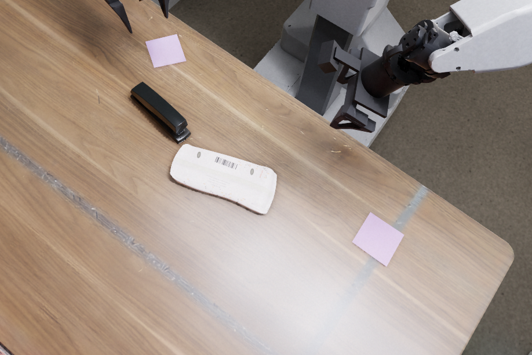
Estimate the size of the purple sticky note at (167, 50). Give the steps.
Actual size ≈ 7.4 cm
Opposite edges: (149, 55), (181, 47)
Size in pixels = √((181 − 149)² + (55 − 47)²) = 33 px
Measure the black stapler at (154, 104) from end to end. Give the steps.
Actual size ≈ 15.6 cm
Opposite edges: (135, 86), (188, 137)
Size in pixels = √((188 − 135)² + (137 − 86)²) = 74 px
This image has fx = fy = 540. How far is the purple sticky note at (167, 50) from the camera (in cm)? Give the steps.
Distance = focal length × actual size / size in pixels = 540 × 7.4 / 33 = 121.1 cm
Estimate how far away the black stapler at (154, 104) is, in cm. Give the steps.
Distance = focal length × actual size / size in pixels = 540 × 15.6 / 74 = 113.8 cm
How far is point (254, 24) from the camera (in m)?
2.38
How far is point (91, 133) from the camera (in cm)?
112.4
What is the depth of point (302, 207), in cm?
108.5
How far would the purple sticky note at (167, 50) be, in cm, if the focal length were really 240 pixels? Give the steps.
Distance = focal length × actual size / size in pixels = 240 × 7.4 / 33 = 53.8 cm
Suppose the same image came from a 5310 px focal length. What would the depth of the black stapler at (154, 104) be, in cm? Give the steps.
Distance = focal length × actual size / size in pixels = 5310 × 15.6 / 74 = 1119.4 cm
